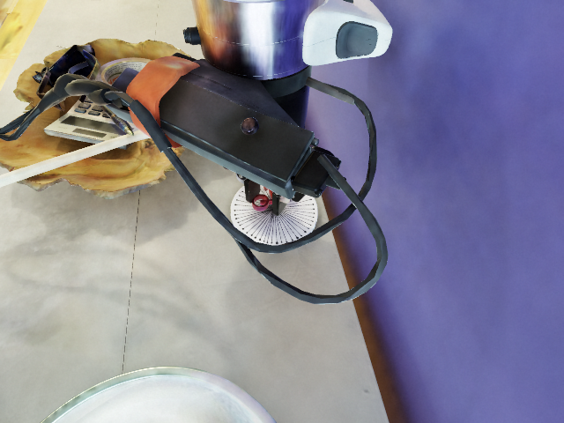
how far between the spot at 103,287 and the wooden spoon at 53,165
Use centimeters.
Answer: Between the spot at 103,287 and the wooden spoon at 53,165, the distance is 14.0 cm.
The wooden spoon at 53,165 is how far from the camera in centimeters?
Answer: In this image, the depth of the wooden spoon at 53,165 is roughly 35.3 cm.
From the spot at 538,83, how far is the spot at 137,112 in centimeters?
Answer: In the real scene, the spot at 538,83 and the spot at 137,112 are separated by 19.8 cm, point to point.
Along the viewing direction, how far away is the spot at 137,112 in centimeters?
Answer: In camera coordinates, the spot at 137,112 has a depth of 19.4 cm.
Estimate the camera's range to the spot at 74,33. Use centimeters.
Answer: The camera's distance to the spot at 74,33 comes out to 62.3 cm.
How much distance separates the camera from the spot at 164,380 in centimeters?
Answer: The distance between the lens and the spot at 164,380 is 23.3 cm.
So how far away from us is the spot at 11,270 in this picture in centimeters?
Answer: The spot at 11,270 is at a depth of 34.6 cm.
